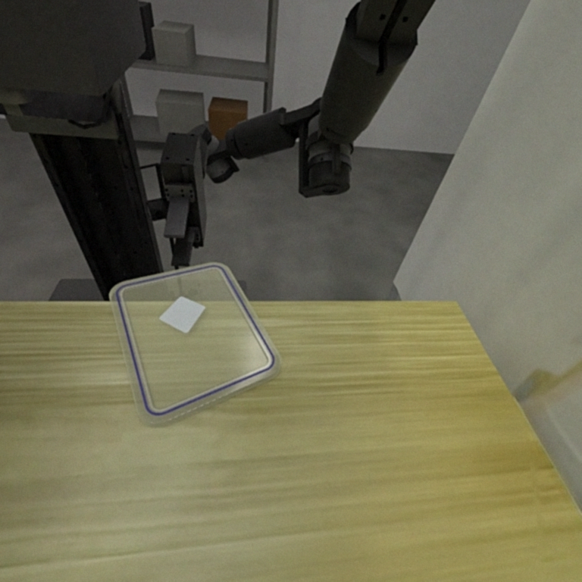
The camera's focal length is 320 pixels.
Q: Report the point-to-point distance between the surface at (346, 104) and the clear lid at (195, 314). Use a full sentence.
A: The 3D distance between the surface at (346, 104) and the clear lid at (195, 314) comes to 30.1 cm.
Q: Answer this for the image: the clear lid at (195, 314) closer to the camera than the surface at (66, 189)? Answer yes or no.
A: Yes.
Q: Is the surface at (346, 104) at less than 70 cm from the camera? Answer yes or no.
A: Yes.
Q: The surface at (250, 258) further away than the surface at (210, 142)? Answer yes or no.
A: Yes.
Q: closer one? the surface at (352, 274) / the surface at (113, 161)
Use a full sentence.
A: Measured from the camera, the closer of the surface at (352, 274) and the surface at (113, 161) is the surface at (113, 161).
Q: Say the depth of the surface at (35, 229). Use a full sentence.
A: Relative to the camera, the surface at (35, 229) sits at a depth of 154.8 cm.
